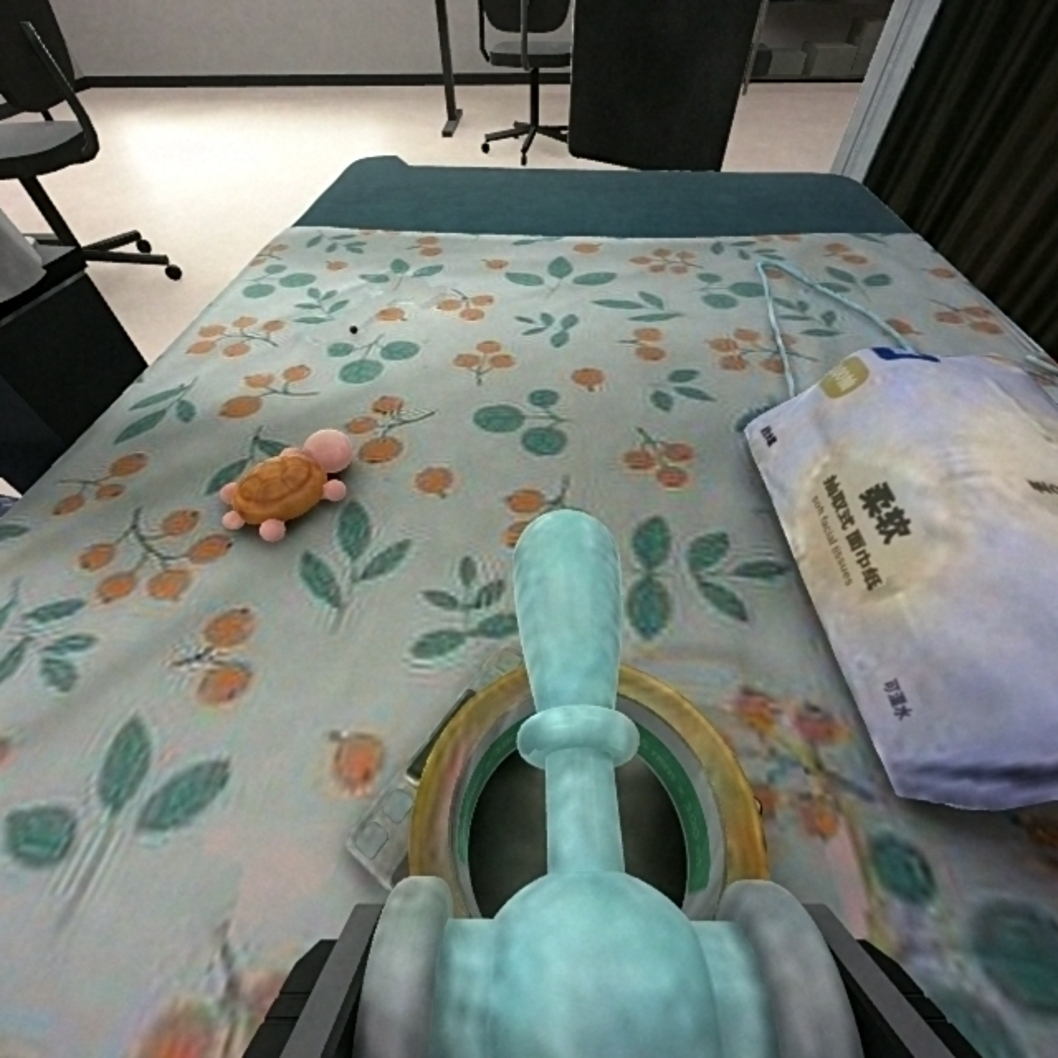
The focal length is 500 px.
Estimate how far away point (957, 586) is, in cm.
19.4
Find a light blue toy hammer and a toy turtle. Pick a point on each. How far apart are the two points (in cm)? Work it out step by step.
Light blue toy hammer: at (769, 961), depth ≈ 7.6 cm
Toy turtle: at (288, 485), depth ≈ 28.5 cm
Offset across the image ≈ 19.6 cm
Depth offset = 28.5 − 7.6 = 20.9 cm
Straight-line distance = √(offset across the image² + depth offset²) = √(19.6² + 20.9²) = 28.7 cm
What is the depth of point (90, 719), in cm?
22.4
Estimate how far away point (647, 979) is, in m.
0.072
